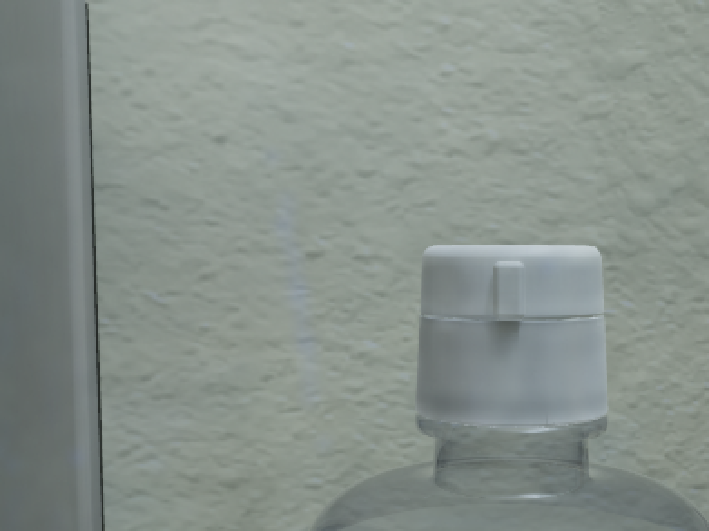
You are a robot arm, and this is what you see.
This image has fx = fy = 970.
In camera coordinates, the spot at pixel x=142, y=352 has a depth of 0.320 m.
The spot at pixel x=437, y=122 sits 0.307 m from the camera.
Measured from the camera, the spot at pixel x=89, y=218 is 0.319 m away.
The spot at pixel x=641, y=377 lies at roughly 0.301 m from the camera.
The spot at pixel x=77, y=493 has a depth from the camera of 0.314 m.
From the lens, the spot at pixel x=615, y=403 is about 0.302 m away.
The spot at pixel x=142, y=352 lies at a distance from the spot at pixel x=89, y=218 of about 0.046 m.
